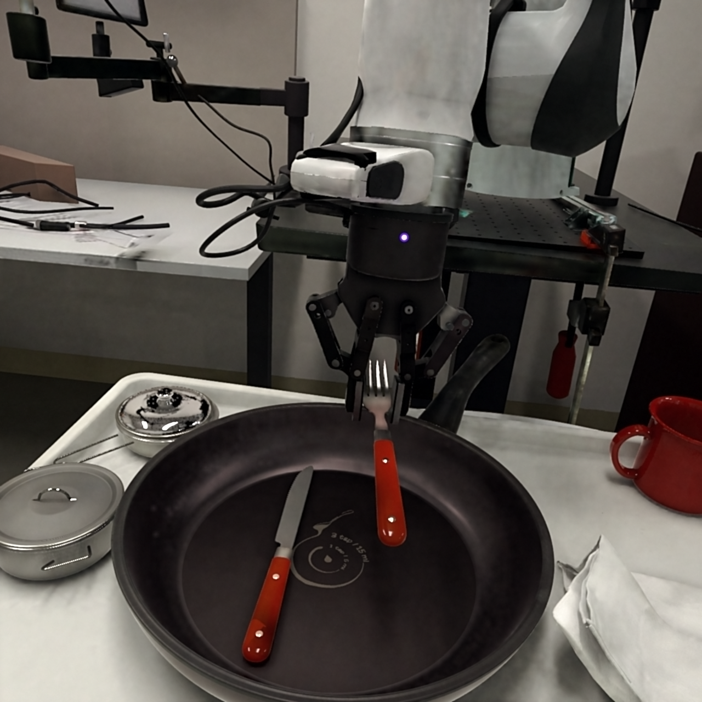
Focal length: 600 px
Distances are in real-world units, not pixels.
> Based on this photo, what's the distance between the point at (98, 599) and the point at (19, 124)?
72.6 inches
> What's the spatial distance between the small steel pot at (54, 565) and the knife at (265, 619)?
5.8 inches
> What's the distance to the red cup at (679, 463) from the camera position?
21.3 inches
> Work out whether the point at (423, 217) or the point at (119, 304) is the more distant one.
the point at (119, 304)
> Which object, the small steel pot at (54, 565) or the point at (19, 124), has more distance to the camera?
the point at (19, 124)
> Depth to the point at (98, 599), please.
16.6 inches
